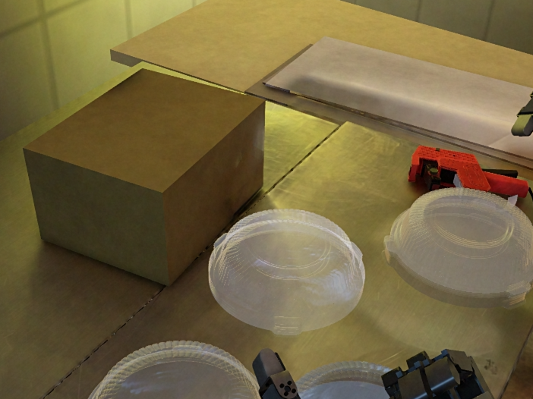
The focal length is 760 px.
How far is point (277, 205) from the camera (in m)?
1.35
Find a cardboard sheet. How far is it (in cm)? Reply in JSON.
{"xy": [513, 159], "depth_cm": 153.1}
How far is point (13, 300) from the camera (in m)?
1.14
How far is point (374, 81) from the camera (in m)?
1.77
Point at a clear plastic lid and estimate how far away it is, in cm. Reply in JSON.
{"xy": [496, 230], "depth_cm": 118.4}
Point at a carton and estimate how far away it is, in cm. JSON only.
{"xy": [105, 199], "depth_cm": 112.5}
